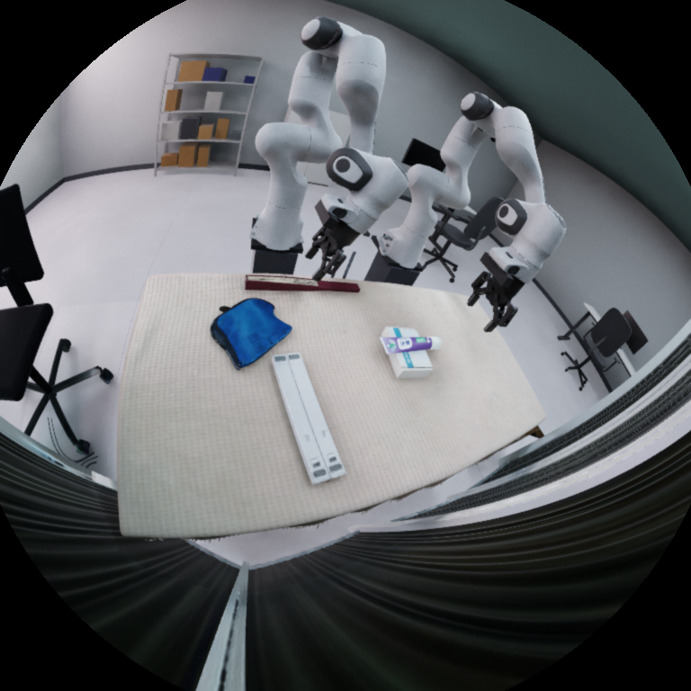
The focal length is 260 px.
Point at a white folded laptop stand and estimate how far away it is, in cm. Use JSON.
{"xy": [327, 462], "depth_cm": 41.8}
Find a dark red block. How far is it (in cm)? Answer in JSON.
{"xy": [265, 283], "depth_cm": 63.4}
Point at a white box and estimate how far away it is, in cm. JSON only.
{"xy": [419, 362], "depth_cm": 62.1}
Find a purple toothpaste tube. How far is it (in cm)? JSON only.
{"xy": [400, 343], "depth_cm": 61.8}
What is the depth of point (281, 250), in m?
0.785
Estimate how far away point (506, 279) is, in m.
0.455
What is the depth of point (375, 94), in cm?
37.9
